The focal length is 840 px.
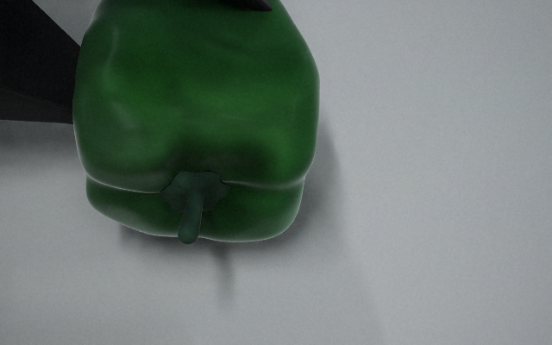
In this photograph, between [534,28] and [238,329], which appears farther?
[534,28]

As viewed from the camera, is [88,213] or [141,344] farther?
[88,213]

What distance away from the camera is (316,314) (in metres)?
0.26

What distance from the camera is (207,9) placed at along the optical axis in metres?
0.25

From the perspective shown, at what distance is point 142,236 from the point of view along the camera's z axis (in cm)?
27.3

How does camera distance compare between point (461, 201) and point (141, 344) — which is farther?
point (461, 201)

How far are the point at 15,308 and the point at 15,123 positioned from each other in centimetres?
7.5

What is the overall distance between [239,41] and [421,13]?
134mm

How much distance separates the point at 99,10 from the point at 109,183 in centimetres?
5.1

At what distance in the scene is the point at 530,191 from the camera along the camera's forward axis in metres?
0.29

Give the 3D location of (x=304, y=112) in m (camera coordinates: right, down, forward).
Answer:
(0.007, -0.016, 0.222)

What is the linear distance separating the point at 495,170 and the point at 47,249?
156mm

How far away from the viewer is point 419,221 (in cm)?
28.4

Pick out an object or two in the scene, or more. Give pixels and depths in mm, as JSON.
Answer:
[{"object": "green pepper", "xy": [211, 127], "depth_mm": 216}]

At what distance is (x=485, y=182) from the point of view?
0.30 meters

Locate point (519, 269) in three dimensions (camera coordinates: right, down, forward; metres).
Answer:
(0.079, 0.032, 0.275)

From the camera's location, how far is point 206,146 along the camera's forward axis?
0.22 m

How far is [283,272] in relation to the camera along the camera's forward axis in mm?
268
